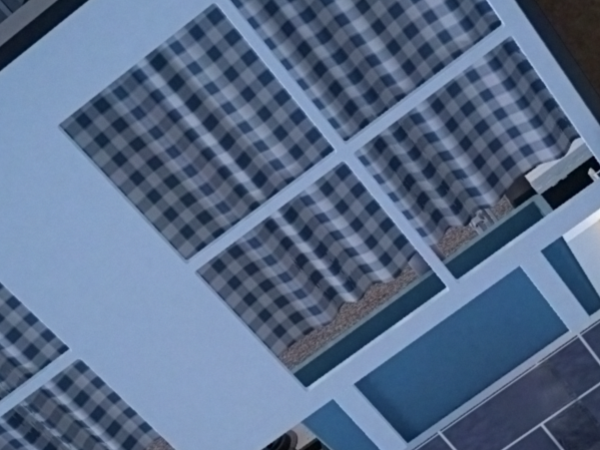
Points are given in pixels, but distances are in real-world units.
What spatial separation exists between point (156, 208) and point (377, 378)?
0.703ft

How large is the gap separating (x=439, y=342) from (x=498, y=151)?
0.151m

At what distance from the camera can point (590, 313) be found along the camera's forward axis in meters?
0.902

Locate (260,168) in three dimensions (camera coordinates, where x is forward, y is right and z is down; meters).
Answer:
(0.833, -0.028, -0.040)

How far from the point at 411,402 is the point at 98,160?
30.3 cm

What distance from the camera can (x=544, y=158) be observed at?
2.812 ft

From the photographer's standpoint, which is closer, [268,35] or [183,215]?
[268,35]

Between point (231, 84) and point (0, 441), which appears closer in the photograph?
point (231, 84)

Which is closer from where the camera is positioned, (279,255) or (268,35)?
(268,35)

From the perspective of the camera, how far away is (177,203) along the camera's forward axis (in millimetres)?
837

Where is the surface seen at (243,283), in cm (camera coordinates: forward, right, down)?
(87.1, -4.1, 4.3)

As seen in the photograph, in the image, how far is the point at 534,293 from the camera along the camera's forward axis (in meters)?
0.887

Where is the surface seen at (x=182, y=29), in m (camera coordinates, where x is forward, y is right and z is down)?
(0.779, -0.077, -0.127)

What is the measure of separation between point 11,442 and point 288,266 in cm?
25.0

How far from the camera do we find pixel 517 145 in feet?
2.803

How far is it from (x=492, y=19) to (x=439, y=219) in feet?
0.496

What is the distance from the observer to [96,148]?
2.648ft

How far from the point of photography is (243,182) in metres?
0.834

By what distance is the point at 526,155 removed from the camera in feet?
2.817

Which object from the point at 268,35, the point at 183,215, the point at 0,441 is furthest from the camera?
the point at 0,441

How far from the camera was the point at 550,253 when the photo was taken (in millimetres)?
875

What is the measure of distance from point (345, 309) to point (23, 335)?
160.0 cm

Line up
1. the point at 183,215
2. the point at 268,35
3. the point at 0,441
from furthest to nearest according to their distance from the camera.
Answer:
1. the point at 0,441
2. the point at 183,215
3. the point at 268,35
